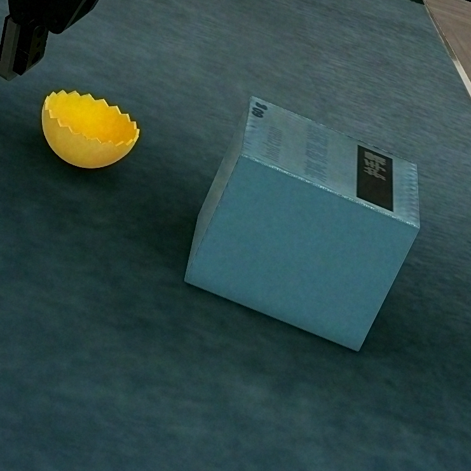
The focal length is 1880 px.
the yellow scalloped small cup real width	4.5 cm
the blue box grasp width	9.7 cm
measured depth of the blue box	82.8 cm
est. distance the blue box at (304, 237) to the yellow scalloped small cup at (89, 146)	11.8 cm
